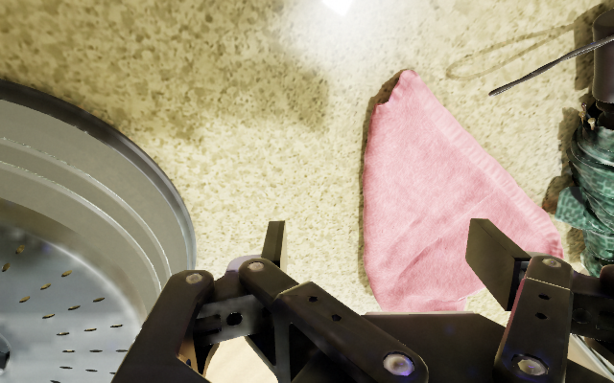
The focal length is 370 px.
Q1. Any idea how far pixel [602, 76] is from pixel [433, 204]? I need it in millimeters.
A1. Around 149 millimeters.

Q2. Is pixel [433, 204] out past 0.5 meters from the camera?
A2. Nope.

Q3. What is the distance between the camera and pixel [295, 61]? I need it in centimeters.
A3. Around 23.7 centimeters.

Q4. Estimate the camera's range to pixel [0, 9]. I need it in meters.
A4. Around 0.193 meters.

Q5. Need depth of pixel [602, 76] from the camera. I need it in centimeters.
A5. Around 26.3 centimeters.

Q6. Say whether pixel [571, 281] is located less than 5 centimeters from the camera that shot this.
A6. Nope.

